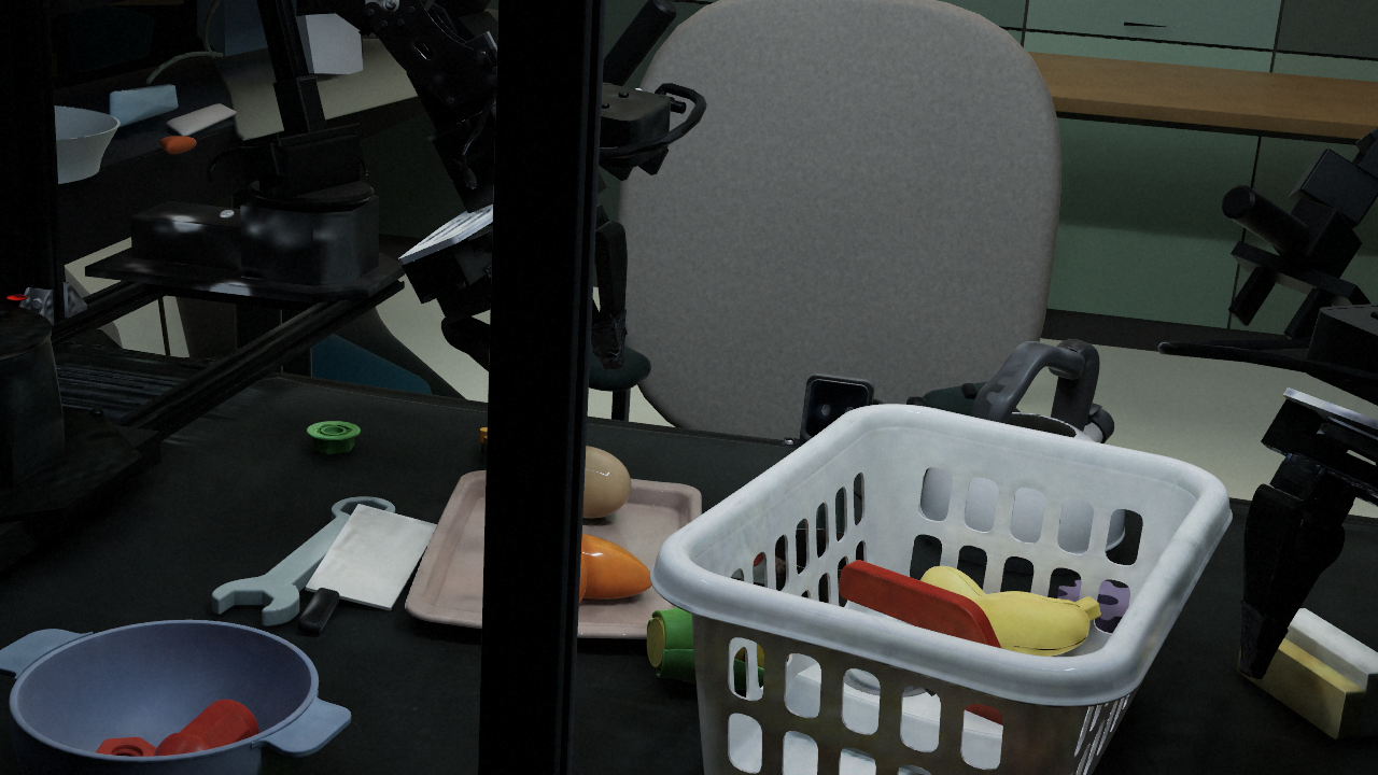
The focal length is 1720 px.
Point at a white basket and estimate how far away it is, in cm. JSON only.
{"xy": [1064, 691], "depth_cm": 63.1}
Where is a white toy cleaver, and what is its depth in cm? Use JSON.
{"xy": [357, 577], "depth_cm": 92.3}
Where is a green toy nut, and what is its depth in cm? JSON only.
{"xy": [321, 435], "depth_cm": 111.1}
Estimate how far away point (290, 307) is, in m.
1.43
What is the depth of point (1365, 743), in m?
0.83
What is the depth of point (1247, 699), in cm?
87.1
